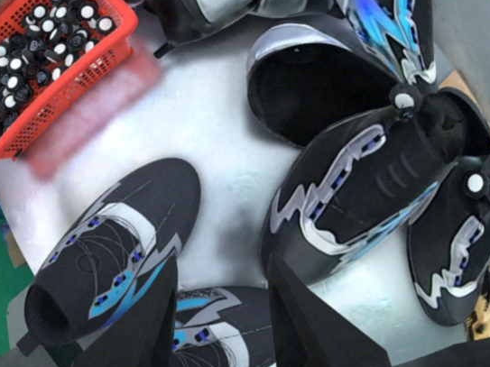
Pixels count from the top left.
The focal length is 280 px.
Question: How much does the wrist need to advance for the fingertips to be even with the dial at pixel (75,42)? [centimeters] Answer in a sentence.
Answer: The fingertips would come level with the dial at pixel (75,42) after a forward move of 29.8 centimeters.

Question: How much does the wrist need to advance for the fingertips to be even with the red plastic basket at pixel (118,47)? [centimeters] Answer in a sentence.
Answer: The fingertips would come level with the red plastic basket at pixel (118,47) after a forward move of 26.8 centimeters.

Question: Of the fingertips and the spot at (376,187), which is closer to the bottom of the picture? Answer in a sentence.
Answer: The fingertips are closer to the bottom edge than the spot at (376,187).

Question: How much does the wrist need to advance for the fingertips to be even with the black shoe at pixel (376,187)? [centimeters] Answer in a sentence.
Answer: The fingertips would come level with the black shoe at pixel (376,187) after a forward move of 9.0 centimeters.

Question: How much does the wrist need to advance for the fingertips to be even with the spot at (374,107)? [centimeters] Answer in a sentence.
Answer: The fingertips would come level with the spot at (374,107) after a forward move of 21.5 centimeters.

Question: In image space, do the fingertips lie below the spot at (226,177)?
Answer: Yes.

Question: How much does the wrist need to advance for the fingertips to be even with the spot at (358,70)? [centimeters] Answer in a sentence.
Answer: The fingertips would come level with the spot at (358,70) after a forward move of 22.6 centimeters.

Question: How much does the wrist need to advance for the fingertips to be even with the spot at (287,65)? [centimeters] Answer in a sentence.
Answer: The fingertips would come level with the spot at (287,65) after a forward move of 26.6 centimeters.

